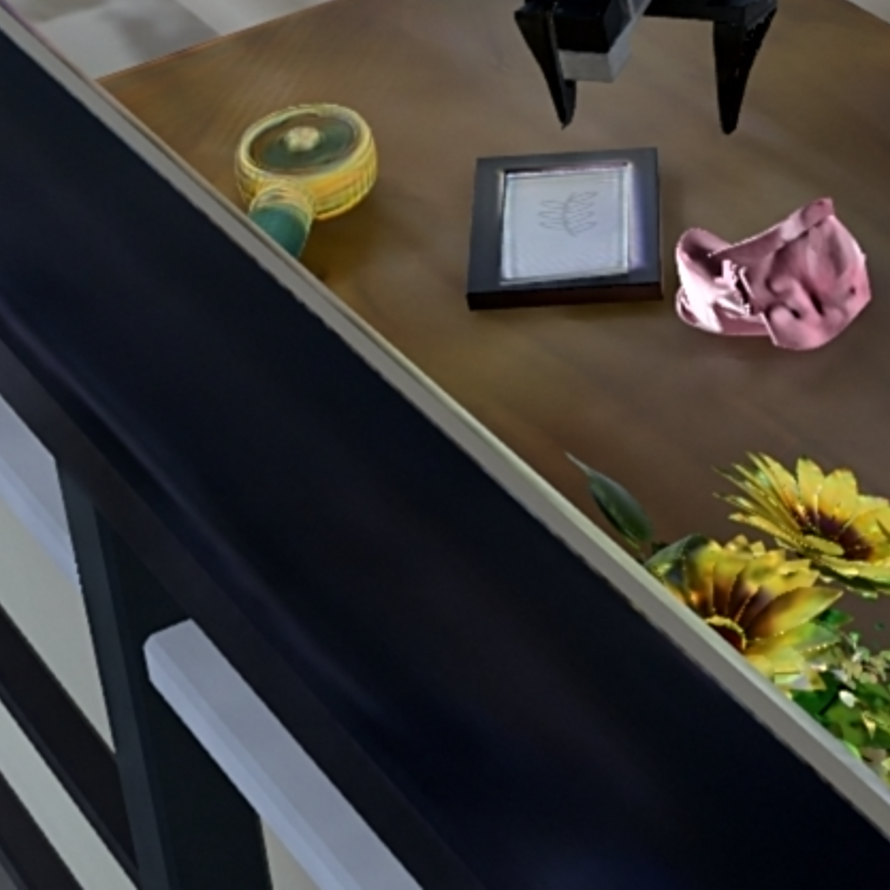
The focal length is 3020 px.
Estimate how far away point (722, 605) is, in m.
1.196
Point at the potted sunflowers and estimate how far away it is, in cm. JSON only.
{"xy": [726, 579], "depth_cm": 120.2}
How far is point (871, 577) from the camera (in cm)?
122.3
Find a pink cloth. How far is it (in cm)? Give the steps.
Position in the image: (792, 263)
Opposite edges: (677, 305), (864, 263)
Apparent size = √((864 − 677)² + (305 − 263)²) = 192 px
Real size ≈ 10.6 cm
Depth = focal length × real size ÷ apparent size = 3020 × 10.6 ÷ 192 = 166.7 cm
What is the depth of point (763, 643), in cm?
117.8
